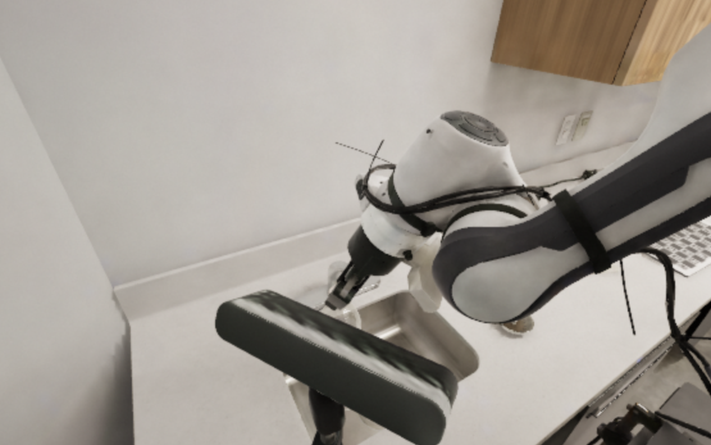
Question: need distance the point at (63, 268) to the point at (709, 63)
In centimeters, please.
Answer: ~88.8 centimeters

Question: Which is at a greater distance from the camera, the point at (63, 268) or the point at (709, 63)?
Answer: Farther: the point at (63, 268)

Question: Given the point at (105, 171) and the point at (510, 314), return the one closer to the camera.
Answer: Looks like the point at (510, 314).

Question: i need the depth for the point at (37, 295)
In centimeters, please.
Answer: The depth is 59.7 centimeters.

Question: Say the depth of the point at (287, 101). In centimeters, please.
Answer: Close to 72.7 centimeters.

Question: Compute the depth of the point at (315, 404) in camera coordinates. In centimeters, please.
Answer: About 24.7 centimeters.

Question: Please give distance of the point at (37, 295) from the point at (315, 404). In centimeters, please.
Answer: About 62.3 centimeters apart.

